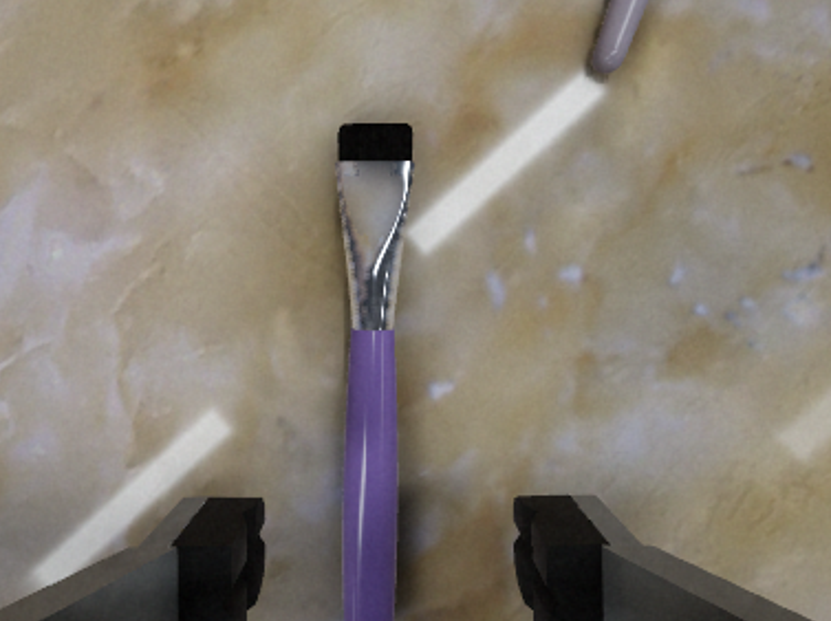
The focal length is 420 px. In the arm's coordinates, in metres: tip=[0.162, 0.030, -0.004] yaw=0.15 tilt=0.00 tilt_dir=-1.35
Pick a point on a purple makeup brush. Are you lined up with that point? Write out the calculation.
Purple makeup brush: pixel (371, 567)
Going straight down, the gripper lands at: (388, 471)
Gap right in the picture ~ -0.004 m
Gap up in the picture ~ -0.023 m
Picture right, in the arm's axes = (cos(yaw), sin(yaw)) = (cos(0.15), sin(0.15)) = (0.989, 0.149)
Picture up, in the arm's axes = (-sin(yaw), cos(yaw)) = (-0.149, 0.989)
Move = gap right * picture right + gap up * picture up = -0.004 * (0.989, 0.149) + (-0.023) * (-0.149, 0.989) = (-0.001, -0.023) m
Goal = tip + move = (0.162, 0.030) + (-0.001, -0.023) = (0.161, 0.007) m
Length of the move = sqrt((-0.001)**2 + (-0.023)**2) = 0.023 m
Lined up (within 0.02 m)? 0.023 >= 0.02, so no
